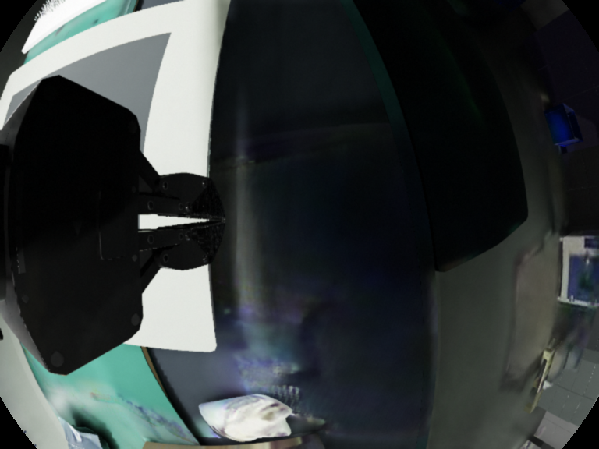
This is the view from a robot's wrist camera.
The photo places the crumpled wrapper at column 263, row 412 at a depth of twenty-three centimetres.
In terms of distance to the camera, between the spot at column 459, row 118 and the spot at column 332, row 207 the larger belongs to the spot at column 459, row 118.
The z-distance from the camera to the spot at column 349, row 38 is thirty-one centimetres.
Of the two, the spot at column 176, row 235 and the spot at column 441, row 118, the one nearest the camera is the spot at column 176, row 235.
